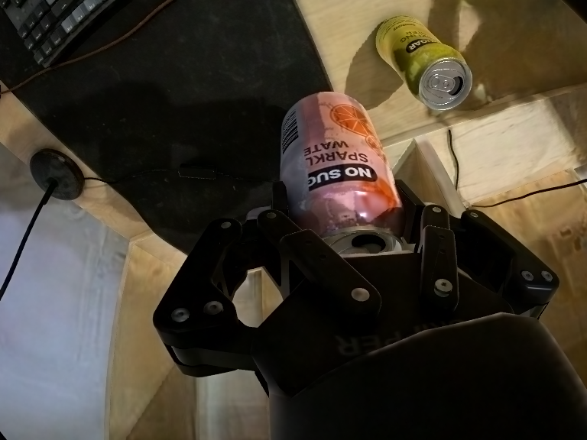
Operator: In this wrist-cam shot, should you move up or down to point straight at the yellow can near (432, 85)?
(A) down
(B) up
Robot: B
Operator: how far the cord switch near (196, 170) from gripper fingers
(A) 44 centimeters
(B) 64 centimeters
(C) 30 centimeters
Robot: C
Operator: Tell me whether the yellow can near (432, 85) is left or right of the end effector.
(A) left
(B) right
Robot: B
Operator: Project the fingertip-to-yellow can near (432, 85) vector onto the approach axis: how long is it?
(A) 15 centimeters
(B) 2 centimeters
(C) 8 centimeters
(D) 4 centimeters
Robot: C
